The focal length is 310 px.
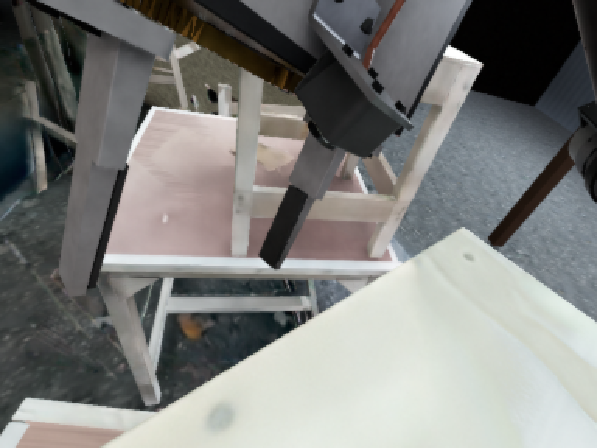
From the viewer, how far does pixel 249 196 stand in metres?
0.499

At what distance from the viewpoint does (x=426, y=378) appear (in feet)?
0.232

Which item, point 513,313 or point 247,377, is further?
point 513,313

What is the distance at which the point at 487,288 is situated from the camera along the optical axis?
9.8 cm

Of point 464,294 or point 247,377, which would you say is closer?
point 247,377

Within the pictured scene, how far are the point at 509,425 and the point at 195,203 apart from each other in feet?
2.182

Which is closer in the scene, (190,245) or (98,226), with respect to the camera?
(98,226)

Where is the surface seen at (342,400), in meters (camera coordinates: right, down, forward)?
(0.009, 0.036, 0.064)

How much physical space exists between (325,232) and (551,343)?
593mm

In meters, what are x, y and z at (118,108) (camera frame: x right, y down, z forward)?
(-0.044, -0.029, 0.082)

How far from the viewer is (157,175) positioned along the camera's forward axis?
71.8cm

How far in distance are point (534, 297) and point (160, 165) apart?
30.38 inches

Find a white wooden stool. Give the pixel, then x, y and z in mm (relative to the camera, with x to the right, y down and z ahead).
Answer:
(383, 209), at (154, -27, 556)

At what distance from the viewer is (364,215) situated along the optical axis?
1.837 ft

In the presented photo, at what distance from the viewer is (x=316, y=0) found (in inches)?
3.48

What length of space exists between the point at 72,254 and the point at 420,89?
0.519ft

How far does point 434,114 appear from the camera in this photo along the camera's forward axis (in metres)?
0.451

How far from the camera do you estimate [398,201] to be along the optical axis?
54.7 cm
